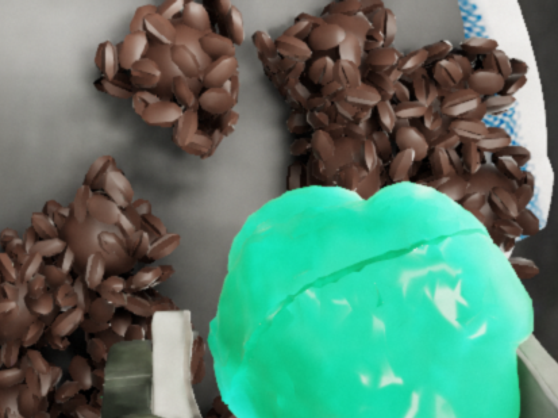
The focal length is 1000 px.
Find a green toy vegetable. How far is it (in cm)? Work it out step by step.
Pixel: (364, 346)
Opposite edges: (209, 334), (530, 334)
Apparent size = 530 − 209 = 321 px
True size ≈ 4.9 cm
Depth = focal length × true size / apparent size = 1000 × 4.9 / 321 = 15.3 cm
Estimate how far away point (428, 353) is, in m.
0.142
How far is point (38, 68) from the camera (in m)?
0.260
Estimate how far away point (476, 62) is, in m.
0.262
